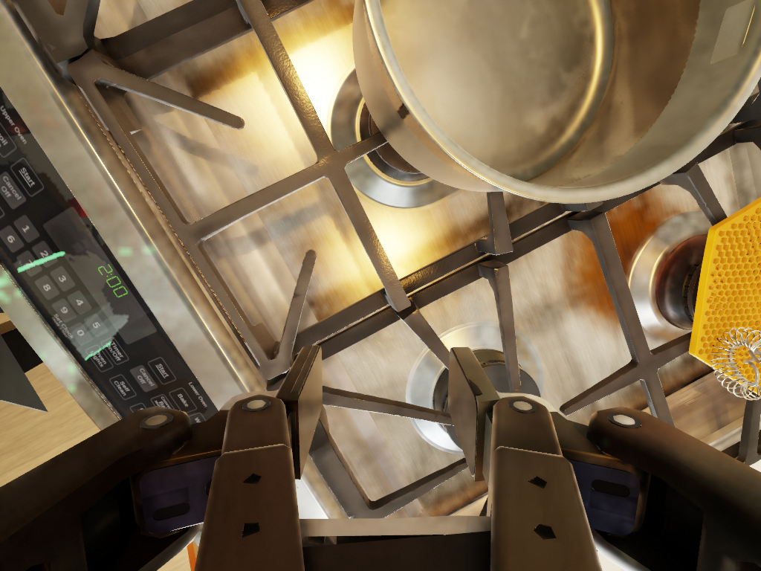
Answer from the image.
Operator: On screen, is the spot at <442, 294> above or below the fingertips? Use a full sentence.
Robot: In the image, the spot at <442, 294> is above the fingertips.
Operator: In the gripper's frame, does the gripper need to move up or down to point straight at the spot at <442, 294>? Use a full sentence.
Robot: In the end effector's frame, pointing straight at the spot at <442, 294> requires the gripper to move down.
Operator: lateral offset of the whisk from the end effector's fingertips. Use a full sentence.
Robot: Measured left/right from the fingertips, the whisk sits 260 millimetres to the right.
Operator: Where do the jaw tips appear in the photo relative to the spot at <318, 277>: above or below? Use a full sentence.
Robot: The jaw tips appear below the spot at <318, 277> in the photo.
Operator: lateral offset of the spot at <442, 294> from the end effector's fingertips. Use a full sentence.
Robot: Measured left/right from the fingertips, the spot at <442, 294> sits 45 millimetres to the right.
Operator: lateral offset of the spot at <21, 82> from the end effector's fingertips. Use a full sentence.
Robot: Measured left/right from the fingertips, the spot at <21, 82> sits 205 millimetres to the left.
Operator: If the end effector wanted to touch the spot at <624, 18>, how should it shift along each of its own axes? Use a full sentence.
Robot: In the end effector's own frame, reaching the spot at <624, 18> takes a move of 139 millimetres to the right, 159 millimetres up and 135 millimetres forward.
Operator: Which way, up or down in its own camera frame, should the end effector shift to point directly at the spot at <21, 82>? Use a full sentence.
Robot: In the wrist camera frame, the gripper points at the spot at <21, 82> by going up.
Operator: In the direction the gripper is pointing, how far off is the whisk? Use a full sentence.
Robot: The gripper's remaining advance to be level with the whisk is 139 millimetres.
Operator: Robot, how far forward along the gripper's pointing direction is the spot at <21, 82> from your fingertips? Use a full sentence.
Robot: The gripper's remaining advance to be level with the spot at <21, 82> is 122 millimetres.
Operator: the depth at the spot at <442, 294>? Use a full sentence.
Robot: The spot at <442, 294> has a depth from the camera of 306 millimetres.
